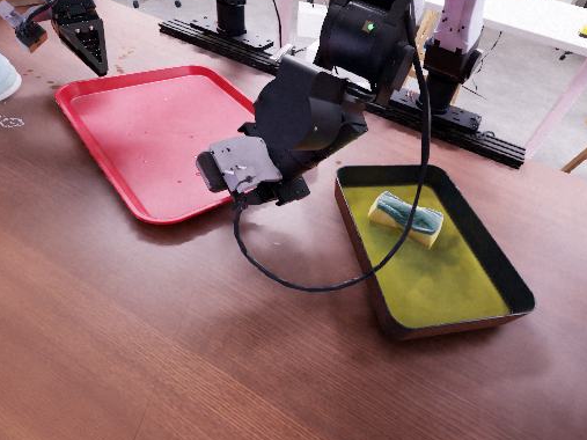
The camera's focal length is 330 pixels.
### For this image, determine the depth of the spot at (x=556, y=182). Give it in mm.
608

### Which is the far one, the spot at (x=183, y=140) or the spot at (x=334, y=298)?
spot at (x=183, y=140)

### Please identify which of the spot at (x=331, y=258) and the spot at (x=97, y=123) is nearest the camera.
spot at (x=331, y=258)

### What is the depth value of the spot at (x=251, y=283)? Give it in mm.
393

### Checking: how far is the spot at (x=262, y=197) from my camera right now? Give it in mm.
388

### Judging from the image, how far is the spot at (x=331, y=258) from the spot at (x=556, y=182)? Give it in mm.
502

